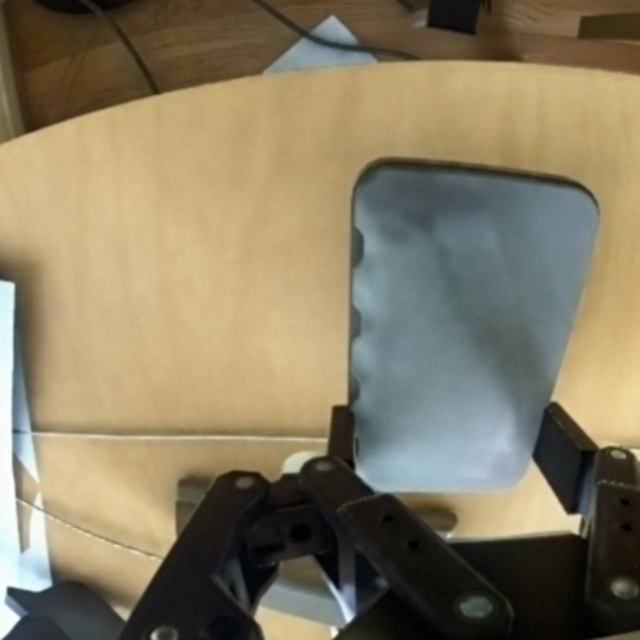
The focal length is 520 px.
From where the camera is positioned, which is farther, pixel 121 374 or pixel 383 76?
pixel 121 374

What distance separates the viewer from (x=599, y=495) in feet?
0.29

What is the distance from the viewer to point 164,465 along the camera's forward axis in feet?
0.76

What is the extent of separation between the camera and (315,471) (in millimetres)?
114

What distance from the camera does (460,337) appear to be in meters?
0.14

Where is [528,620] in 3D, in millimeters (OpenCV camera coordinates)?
(33, 47, 67)

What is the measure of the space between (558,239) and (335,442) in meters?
0.08

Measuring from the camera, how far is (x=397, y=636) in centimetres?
6.8

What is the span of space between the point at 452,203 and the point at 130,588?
11.73 inches

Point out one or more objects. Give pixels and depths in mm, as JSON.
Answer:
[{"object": "dark grey rounded slab", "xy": [468, 291], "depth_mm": 131}]

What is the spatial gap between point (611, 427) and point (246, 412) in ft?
0.56

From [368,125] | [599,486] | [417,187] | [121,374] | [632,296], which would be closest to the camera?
[599,486]

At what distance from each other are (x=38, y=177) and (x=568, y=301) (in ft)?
0.60

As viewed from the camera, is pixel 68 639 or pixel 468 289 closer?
pixel 468 289

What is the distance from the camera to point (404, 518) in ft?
0.29

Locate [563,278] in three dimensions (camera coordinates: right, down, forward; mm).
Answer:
(64, -13, 127)

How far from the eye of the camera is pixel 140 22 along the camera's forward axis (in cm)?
77.7

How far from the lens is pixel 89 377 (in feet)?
0.69
